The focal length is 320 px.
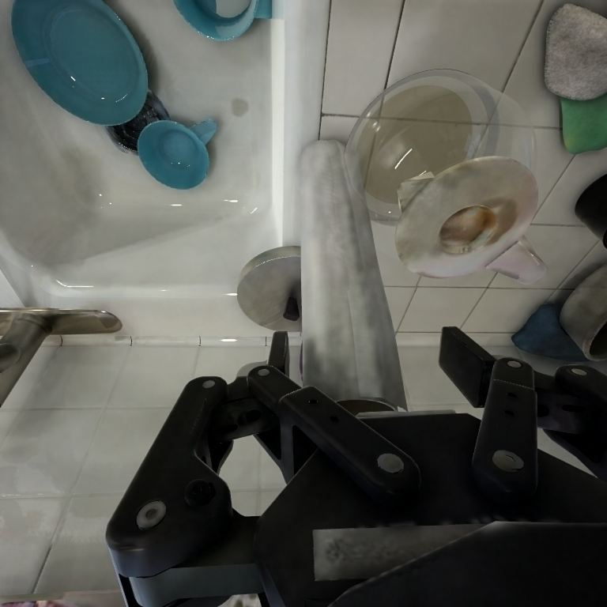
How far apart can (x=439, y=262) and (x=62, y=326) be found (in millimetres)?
548

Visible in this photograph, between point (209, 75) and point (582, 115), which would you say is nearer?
point (582, 115)

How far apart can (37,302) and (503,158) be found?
0.61 m

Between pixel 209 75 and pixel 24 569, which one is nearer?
pixel 24 569

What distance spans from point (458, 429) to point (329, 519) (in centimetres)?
4.5

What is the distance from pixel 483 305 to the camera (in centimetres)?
52.0

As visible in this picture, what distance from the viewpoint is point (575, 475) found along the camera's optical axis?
73 mm

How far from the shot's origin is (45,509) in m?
0.38

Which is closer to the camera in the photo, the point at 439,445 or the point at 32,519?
the point at 439,445

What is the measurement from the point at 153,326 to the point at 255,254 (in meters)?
0.20

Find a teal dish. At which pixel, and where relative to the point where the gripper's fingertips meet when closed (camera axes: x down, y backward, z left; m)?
[86, 41], offset (-0.350, -0.235, 0.305)

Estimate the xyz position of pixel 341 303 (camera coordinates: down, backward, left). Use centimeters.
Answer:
(0.0, -16.7, -2.0)

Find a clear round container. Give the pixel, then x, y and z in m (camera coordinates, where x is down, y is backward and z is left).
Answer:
(476, 150), at (-0.102, -0.213, -0.115)

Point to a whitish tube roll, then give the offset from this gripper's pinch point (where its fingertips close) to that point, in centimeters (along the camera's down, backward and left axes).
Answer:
(329, 288), offset (-2.7, -0.6, 1.6)

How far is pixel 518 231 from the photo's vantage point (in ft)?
0.79

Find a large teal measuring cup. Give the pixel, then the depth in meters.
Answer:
[197, 17], 0.374 meters

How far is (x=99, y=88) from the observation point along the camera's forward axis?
442 mm

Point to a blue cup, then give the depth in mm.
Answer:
[176,153], 510 mm

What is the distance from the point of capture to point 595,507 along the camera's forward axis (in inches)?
2.57

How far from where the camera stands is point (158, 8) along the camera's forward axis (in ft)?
1.27

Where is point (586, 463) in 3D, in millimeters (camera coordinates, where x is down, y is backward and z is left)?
(52, -103, -91)

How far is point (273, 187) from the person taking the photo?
0.52 meters
